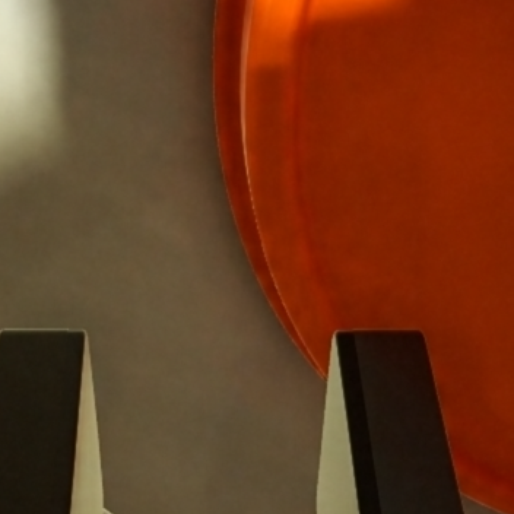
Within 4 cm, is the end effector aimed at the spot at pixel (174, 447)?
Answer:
no
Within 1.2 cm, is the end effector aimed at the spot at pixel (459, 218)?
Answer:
no
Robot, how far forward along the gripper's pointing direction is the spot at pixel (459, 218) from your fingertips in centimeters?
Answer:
4.0 cm
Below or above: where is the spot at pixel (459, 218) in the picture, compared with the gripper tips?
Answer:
above
